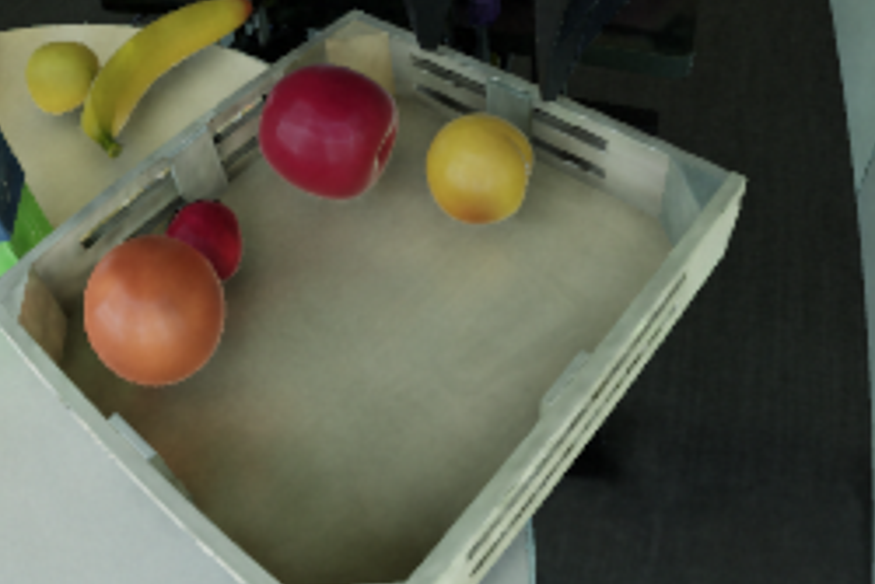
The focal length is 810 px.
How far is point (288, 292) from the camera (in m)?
0.423
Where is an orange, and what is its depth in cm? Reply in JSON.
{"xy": [166, 337], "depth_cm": 34.0}
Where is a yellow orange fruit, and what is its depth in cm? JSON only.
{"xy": [460, 169], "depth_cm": 42.0}
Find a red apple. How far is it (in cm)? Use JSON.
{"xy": [330, 117], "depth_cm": 41.4}
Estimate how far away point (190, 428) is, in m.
0.365
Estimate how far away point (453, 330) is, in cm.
41.0
